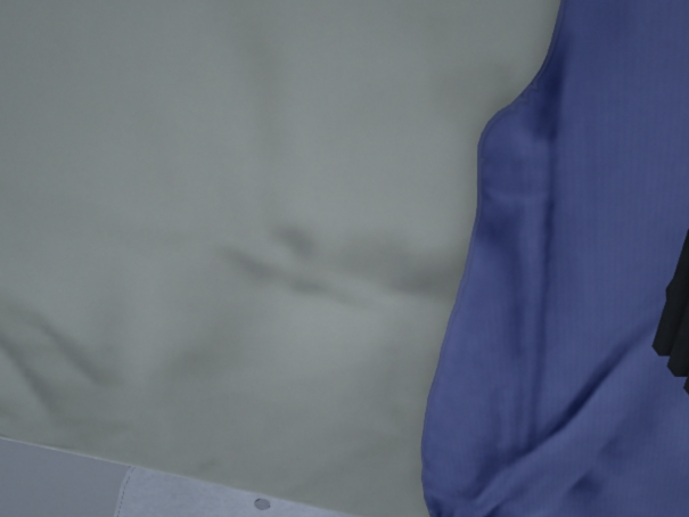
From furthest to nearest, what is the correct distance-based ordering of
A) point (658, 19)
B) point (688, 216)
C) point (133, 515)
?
point (133, 515)
point (688, 216)
point (658, 19)

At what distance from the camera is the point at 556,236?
15.9cm

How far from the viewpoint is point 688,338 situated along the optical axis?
0.065m

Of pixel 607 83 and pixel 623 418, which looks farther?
pixel 623 418

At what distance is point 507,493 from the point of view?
0.671ft

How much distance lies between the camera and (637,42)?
0.448ft

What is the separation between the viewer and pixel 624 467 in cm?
19.7

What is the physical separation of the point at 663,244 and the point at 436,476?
107mm

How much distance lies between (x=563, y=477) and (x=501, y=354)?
0.061 m

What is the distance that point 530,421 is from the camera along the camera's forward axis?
187mm

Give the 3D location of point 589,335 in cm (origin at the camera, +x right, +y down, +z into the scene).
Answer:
(7.2, 2.3, 17.2)

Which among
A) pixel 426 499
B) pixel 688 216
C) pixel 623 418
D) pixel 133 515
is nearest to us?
pixel 688 216

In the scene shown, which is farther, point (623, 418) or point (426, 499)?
point (426, 499)

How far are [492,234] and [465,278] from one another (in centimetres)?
1.8

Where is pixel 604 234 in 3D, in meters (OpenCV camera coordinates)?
(0.070, -0.007, 0.158)

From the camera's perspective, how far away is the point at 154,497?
1.469ft

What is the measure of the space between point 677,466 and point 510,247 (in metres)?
0.106

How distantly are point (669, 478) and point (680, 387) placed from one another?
0.041 metres

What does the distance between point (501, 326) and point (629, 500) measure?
0.306ft

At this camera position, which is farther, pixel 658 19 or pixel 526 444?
pixel 526 444

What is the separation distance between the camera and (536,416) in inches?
7.32

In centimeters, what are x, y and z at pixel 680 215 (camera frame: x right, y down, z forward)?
(9.0, -1.1, 15.7)

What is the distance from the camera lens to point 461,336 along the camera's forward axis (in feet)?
0.578
